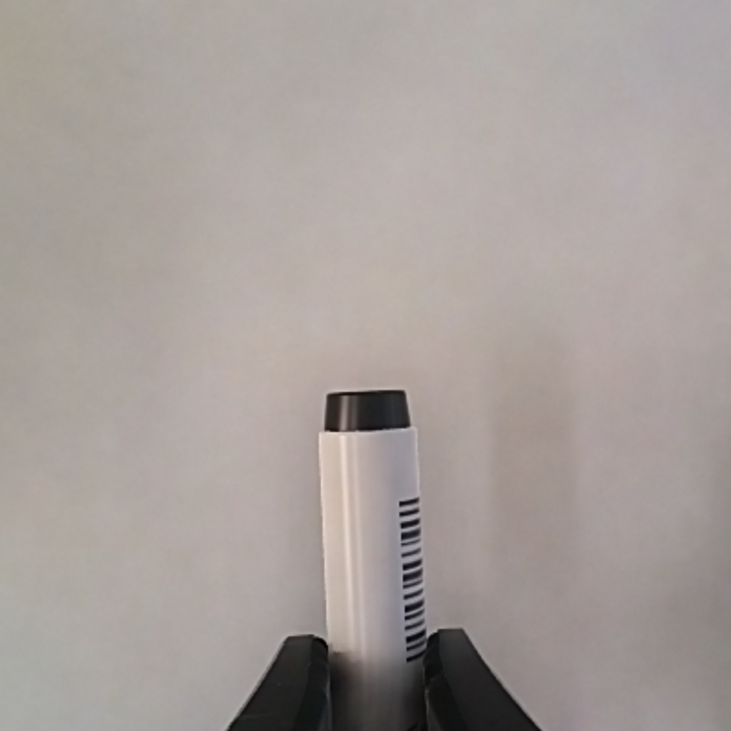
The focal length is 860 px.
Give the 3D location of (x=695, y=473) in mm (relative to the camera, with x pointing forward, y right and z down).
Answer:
(157, 62, 20)

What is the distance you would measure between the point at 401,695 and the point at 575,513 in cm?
6.3

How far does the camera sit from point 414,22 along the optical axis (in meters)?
0.166

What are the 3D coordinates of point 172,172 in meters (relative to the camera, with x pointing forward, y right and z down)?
(0.163, -0.035, -0.035)

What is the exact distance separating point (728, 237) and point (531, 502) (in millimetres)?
63

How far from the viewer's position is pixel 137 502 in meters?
0.158

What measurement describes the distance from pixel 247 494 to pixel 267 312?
0.110 ft

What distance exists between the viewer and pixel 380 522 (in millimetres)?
107

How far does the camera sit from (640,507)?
0.514 ft

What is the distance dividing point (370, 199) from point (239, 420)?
47mm

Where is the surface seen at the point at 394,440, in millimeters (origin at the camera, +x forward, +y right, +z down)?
(108, 4, 9)

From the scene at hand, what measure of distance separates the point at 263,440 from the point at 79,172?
59 millimetres

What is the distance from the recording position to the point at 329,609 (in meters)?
0.110

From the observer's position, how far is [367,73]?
0.540 feet

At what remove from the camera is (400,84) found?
0.540 ft

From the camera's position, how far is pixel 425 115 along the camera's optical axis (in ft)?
0.538

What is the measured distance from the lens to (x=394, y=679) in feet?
0.348
